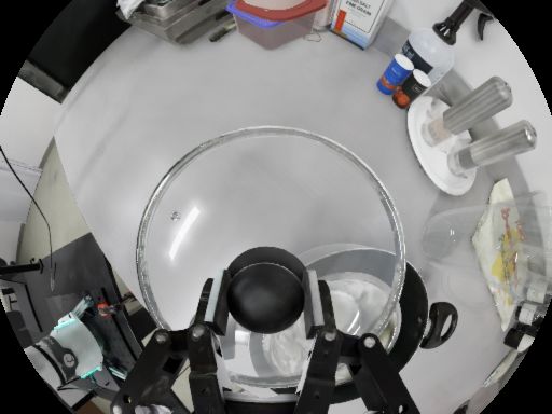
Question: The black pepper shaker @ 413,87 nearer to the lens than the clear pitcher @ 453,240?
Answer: no

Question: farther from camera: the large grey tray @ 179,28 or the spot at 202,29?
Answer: spot at 202,29

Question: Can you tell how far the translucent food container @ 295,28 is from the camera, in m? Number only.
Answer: 0.296

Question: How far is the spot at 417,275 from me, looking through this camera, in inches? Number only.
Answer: 7.8

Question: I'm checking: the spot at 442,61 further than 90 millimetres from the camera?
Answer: yes

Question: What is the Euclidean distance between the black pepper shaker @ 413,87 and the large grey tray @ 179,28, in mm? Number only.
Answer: 492

